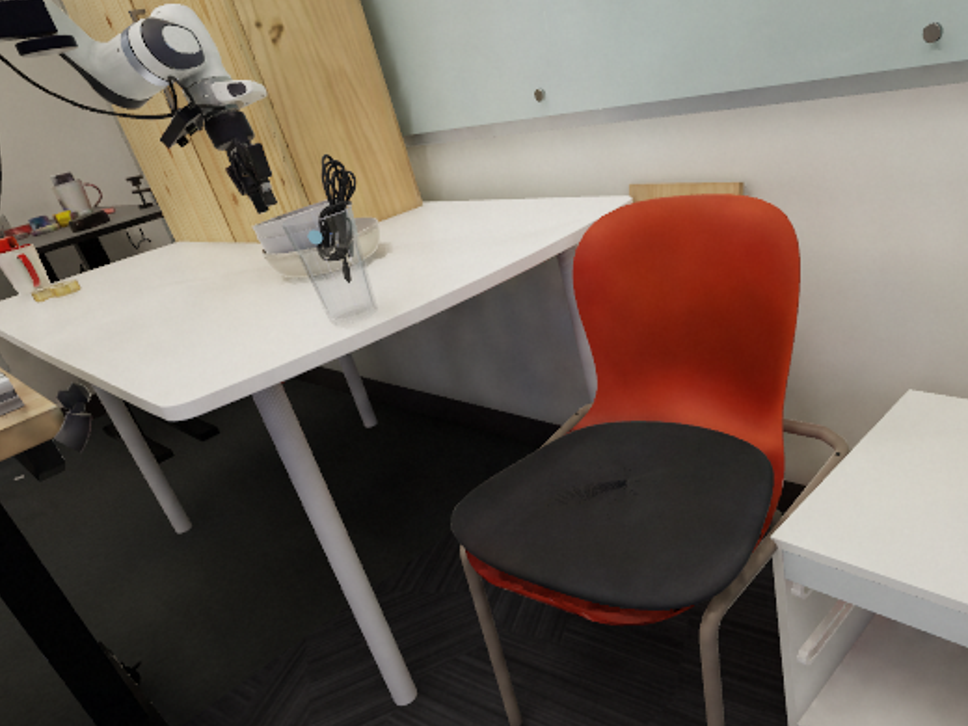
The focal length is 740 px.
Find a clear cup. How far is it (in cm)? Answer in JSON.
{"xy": [332, 255], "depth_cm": 98.5}
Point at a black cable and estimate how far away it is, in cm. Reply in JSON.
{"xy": [347, 179], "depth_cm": 100.2}
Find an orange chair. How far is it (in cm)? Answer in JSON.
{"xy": [693, 453], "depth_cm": 112.5}
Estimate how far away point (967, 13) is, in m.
0.965
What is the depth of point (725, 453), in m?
1.101
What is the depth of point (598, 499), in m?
1.073
